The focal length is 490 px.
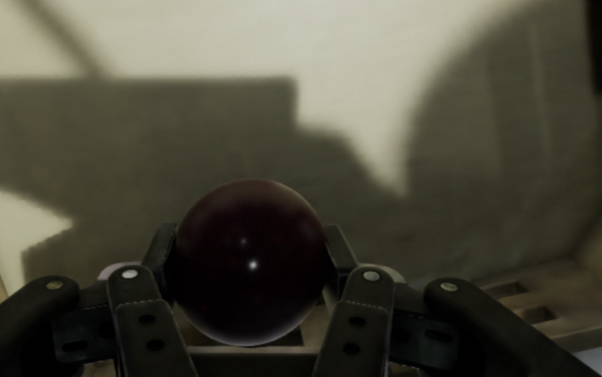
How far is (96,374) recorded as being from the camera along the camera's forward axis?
0.232 metres

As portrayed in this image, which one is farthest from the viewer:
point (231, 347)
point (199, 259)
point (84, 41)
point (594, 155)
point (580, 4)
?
point (594, 155)

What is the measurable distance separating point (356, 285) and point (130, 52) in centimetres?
13.3

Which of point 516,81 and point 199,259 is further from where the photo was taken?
point 516,81

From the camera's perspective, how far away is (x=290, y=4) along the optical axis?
19.8cm

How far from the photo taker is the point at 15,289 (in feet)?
0.719

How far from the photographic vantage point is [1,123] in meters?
0.196

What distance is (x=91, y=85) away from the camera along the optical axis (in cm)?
19.7

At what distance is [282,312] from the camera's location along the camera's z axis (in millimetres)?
148

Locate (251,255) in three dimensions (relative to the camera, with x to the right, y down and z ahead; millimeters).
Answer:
(-15, 19, 142)

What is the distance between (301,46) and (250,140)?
45mm

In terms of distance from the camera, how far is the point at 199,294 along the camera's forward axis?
144 millimetres

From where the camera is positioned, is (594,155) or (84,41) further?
(594,155)

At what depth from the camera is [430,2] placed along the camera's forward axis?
0.671 ft

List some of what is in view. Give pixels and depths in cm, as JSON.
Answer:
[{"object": "dark purple fruit", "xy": [230, 252], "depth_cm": 14.1}]

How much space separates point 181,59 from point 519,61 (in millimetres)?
143

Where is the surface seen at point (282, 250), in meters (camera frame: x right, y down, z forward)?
(-0.006, 0.018, 0.145)

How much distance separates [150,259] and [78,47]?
10.5 centimetres
